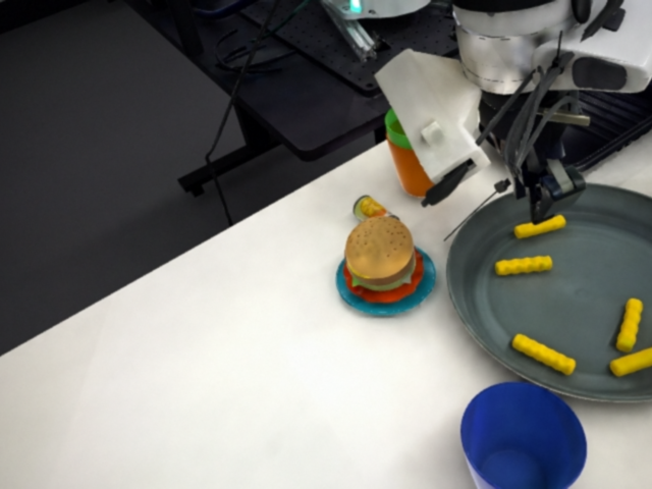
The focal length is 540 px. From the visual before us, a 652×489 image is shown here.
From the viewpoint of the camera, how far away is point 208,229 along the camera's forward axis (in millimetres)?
1798

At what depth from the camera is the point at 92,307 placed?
600 millimetres

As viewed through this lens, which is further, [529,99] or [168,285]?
[168,285]

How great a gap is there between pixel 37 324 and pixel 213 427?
1381 millimetres

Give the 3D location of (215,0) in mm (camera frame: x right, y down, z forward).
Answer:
(-230, -510, 1130)

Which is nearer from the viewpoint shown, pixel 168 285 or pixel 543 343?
pixel 543 343

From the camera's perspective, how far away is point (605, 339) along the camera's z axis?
460 millimetres

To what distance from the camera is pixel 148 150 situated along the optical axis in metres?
2.20

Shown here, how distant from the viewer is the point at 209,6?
3.650ft

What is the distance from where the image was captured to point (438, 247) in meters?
0.58

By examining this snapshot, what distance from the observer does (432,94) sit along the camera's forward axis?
382 millimetres

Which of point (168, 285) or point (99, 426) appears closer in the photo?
point (99, 426)

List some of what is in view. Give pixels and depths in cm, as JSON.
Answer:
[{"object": "toy hamburger", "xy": [372, 258], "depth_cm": 49.6}, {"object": "blue cup", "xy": [514, 449], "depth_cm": 41.3}, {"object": "yellow fry", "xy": [521, 233], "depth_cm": 54.6}]

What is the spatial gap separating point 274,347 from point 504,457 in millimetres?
227

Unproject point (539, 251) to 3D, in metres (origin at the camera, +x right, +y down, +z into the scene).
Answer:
(0.218, 0.007, 0.541)

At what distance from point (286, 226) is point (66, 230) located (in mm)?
1543

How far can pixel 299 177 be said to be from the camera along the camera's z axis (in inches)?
75.34

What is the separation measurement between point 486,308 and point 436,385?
0.303ft
